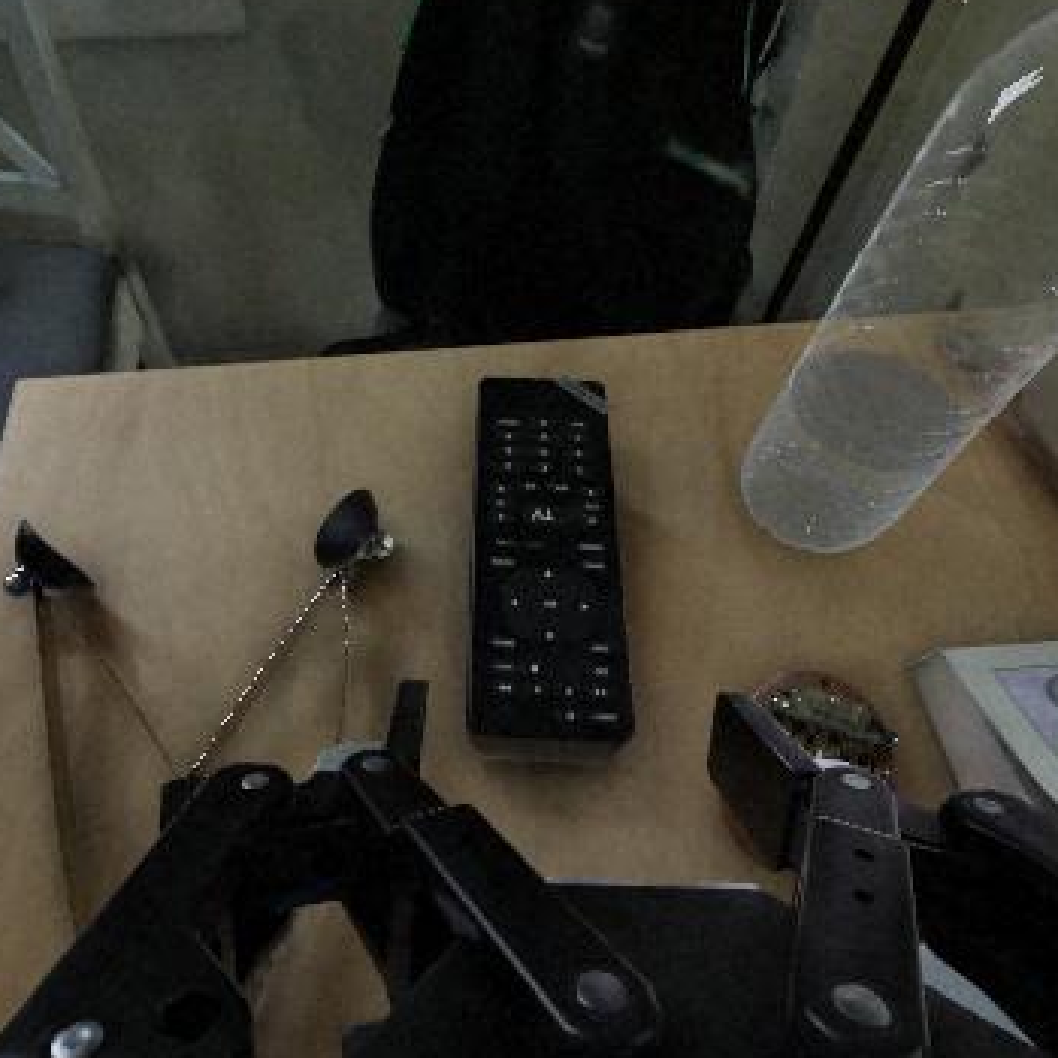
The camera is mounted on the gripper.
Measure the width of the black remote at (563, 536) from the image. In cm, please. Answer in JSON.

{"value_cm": 5.6}

